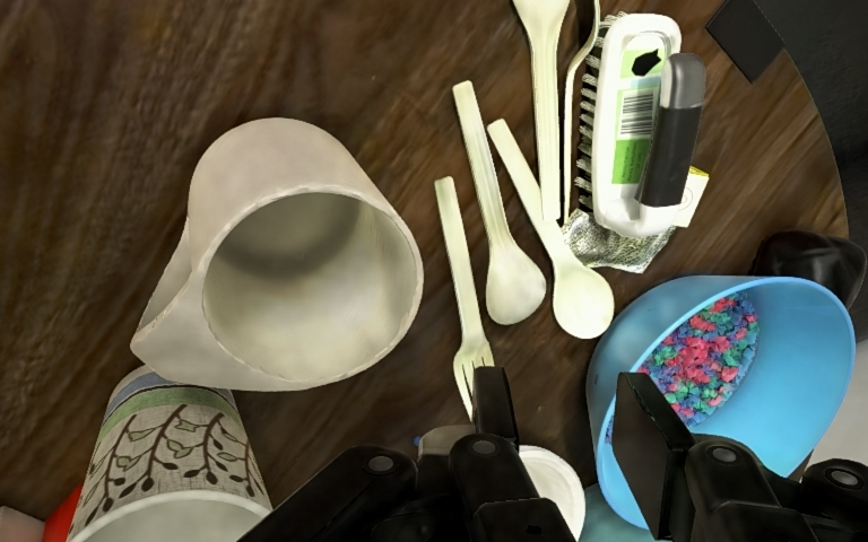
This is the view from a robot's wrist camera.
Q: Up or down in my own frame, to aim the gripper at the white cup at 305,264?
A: You'd move down.
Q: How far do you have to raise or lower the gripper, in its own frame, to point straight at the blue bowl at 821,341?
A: You'd move 80 mm down.
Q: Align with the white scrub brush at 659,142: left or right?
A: That's right.
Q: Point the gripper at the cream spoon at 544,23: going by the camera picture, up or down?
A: Up in the wrist-cam view.
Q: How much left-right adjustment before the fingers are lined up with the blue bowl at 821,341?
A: From here, 206 mm to the right.
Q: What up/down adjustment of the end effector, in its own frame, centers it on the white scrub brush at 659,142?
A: It's 48 mm up in the gripper's frame.
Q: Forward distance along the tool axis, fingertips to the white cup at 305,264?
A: 171 mm or so.
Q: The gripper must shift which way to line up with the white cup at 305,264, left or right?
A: Left, that's it.
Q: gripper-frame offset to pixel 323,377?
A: It's 71 mm to the left, 31 mm down and 84 mm forward.
